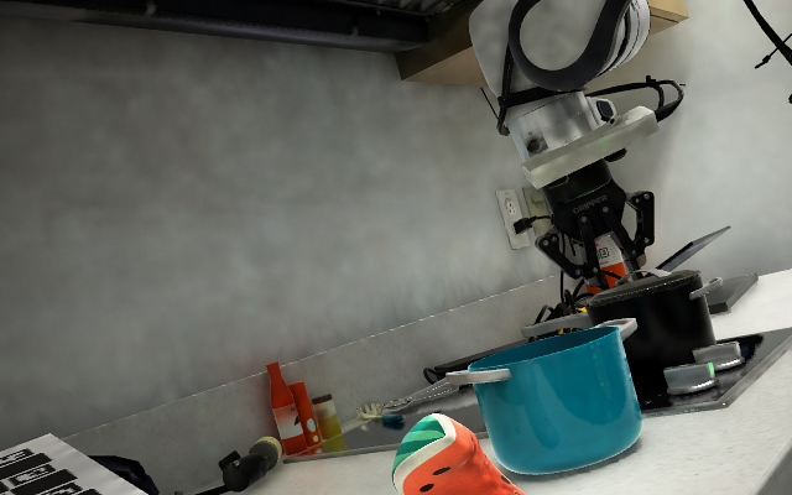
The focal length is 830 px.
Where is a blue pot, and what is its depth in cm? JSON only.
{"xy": [532, 386], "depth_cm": 55.7}
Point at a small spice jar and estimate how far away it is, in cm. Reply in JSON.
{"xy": [326, 400], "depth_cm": 101.1}
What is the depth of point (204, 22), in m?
1.012
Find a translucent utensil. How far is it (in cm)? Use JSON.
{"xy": [431, 390], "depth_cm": 107.3}
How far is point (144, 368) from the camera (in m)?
0.897
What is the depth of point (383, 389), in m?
1.154
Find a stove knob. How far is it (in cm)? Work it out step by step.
Position in the image: (680, 378)
Opposite edges: (667, 383), (715, 375)
Size in the image = sqrt((715 - 667)^2 + (383 - 375)^2) = 49 px
Physical size: about 3.9 cm
Depth = focal length * physical size / size in the image = 830 * 3.9 / 49 = 66.1 cm
